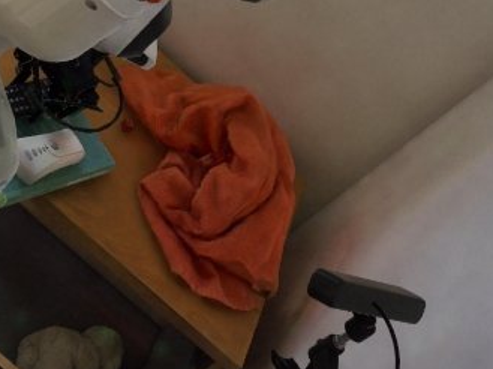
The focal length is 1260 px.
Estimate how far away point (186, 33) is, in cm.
212.1
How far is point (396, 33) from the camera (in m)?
1.991
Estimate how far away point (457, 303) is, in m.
1.492
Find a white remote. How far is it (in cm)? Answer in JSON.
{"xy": [66, 152], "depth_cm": 171.7}
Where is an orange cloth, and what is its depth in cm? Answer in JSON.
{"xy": [195, 209], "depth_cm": 180.6}
